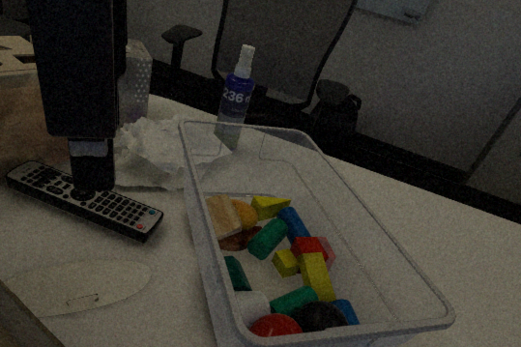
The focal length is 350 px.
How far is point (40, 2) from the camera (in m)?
0.117
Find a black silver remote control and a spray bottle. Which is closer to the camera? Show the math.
Black silver remote control: at (63, 194), depth ≈ 44.3 cm
Spray bottle: at (232, 111), depth ≈ 62.6 cm
Depths: 44.3 < 62.6
Answer: black silver remote control
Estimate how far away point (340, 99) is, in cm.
121.4
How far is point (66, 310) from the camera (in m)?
0.341
